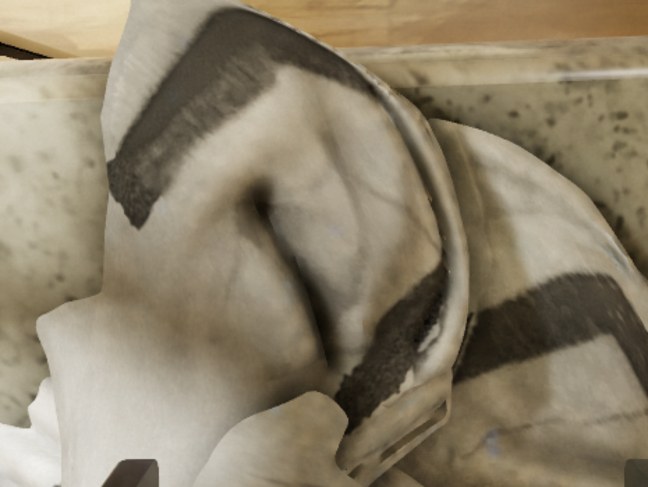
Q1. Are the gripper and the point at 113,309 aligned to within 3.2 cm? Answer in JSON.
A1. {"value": false}

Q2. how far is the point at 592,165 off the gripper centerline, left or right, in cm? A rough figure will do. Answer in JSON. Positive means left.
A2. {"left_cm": -6}

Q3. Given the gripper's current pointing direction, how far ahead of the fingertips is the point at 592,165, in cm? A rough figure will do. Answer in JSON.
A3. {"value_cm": 6}

